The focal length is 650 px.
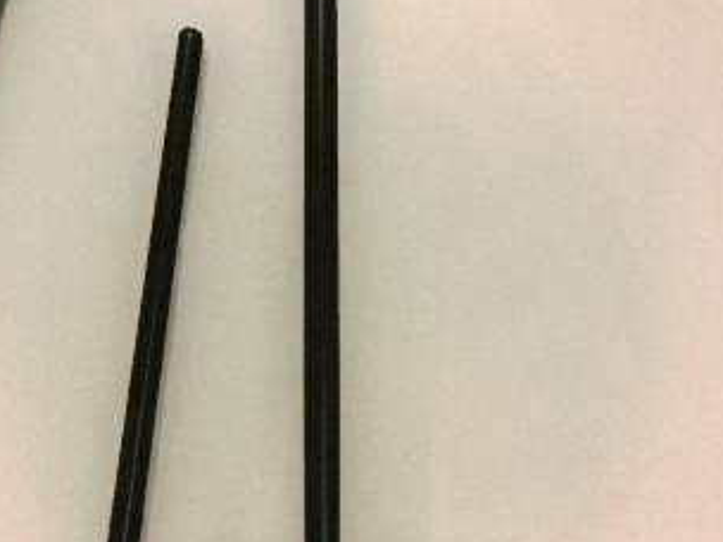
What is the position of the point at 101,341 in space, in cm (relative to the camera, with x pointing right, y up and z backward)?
(-4.8, -1.3, -11.7)

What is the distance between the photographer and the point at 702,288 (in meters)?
0.125

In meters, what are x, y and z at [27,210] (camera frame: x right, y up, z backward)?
(-0.059, 0.010, -0.115)

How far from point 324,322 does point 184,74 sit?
46 mm

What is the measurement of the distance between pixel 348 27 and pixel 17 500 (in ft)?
0.348

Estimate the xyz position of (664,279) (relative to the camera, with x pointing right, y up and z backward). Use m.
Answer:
(0.055, -0.003, -0.124)

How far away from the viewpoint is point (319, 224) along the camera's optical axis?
0.370 ft

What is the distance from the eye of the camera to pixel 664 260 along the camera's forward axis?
12.4 centimetres

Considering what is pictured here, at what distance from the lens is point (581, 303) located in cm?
12.3

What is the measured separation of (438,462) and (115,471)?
0.206ft

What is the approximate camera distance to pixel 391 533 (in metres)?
0.123

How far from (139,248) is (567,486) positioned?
0.093 metres

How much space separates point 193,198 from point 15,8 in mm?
42

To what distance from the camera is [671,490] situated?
0.415ft

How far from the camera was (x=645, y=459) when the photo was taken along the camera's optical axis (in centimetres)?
12.6

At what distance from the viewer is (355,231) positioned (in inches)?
4.71

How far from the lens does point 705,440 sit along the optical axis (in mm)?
127

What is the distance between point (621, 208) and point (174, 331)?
84 mm
